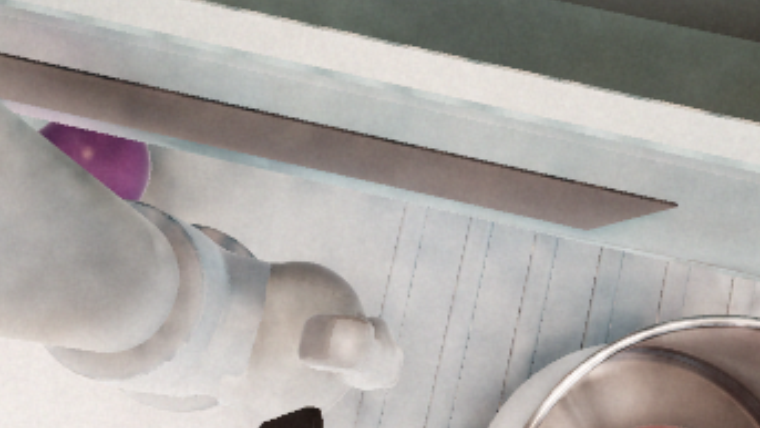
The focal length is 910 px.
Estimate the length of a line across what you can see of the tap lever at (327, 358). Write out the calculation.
True size ≈ 3.0 cm
Edge pixels: (258, 328), (391, 386)
Size in pixels = sqrt((391 - 258)^2 + (386 - 328)^2) = 145 px
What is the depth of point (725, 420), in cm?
23.6
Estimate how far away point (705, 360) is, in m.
0.234
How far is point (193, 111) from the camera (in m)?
0.133
